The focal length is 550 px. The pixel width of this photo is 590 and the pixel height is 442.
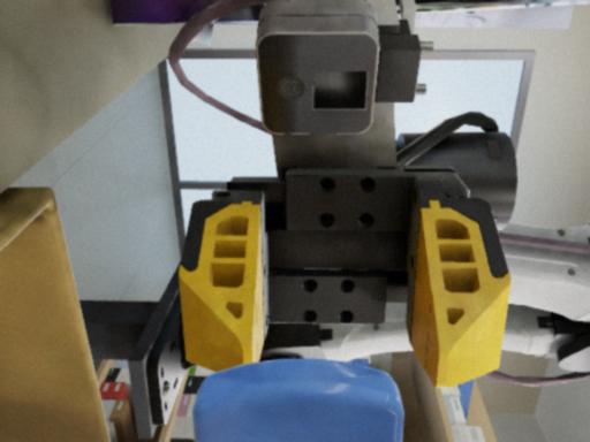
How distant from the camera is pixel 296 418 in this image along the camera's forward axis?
0.078 m

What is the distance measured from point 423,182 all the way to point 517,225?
0.219 meters

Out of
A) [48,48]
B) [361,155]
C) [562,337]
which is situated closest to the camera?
[361,155]

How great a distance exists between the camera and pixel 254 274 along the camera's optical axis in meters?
0.177

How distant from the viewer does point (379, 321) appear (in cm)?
24.1

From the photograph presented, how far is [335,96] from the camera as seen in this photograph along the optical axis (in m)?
0.208

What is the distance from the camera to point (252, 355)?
16.1cm

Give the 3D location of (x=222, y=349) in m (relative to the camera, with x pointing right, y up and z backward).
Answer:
(-0.022, -0.039, -0.167)

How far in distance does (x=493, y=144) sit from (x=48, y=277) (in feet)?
0.823

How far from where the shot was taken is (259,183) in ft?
0.756

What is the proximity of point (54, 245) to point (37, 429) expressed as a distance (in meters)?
0.145

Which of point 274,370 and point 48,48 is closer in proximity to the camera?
point 274,370

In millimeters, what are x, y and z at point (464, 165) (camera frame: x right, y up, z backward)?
(91, 30, -294)

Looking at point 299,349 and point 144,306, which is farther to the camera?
point 144,306

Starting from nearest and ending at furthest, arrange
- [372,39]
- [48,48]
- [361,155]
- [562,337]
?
[372,39], [361,155], [48,48], [562,337]

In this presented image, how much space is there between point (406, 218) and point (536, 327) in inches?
11.40

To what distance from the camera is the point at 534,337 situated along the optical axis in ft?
1.488

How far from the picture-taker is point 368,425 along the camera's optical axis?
78mm

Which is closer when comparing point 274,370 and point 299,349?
point 274,370

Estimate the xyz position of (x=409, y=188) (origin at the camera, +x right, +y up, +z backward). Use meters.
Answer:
(0.046, 0.013, -0.218)

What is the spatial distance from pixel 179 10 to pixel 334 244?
0.733ft

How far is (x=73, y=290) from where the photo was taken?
303 millimetres

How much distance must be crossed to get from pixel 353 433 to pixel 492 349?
11.1 centimetres
